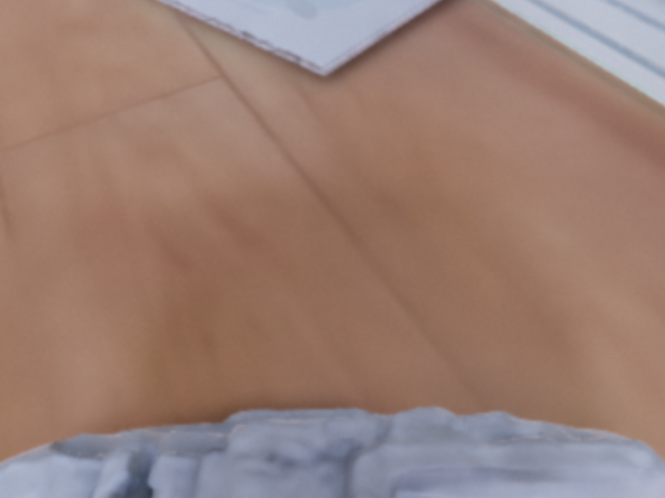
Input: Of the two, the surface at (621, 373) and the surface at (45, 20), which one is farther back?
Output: The surface at (45, 20)
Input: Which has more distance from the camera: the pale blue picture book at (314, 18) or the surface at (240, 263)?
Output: The pale blue picture book at (314, 18)
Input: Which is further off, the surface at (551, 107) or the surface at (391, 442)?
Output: The surface at (551, 107)
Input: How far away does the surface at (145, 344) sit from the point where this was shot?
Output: 10.4 inches
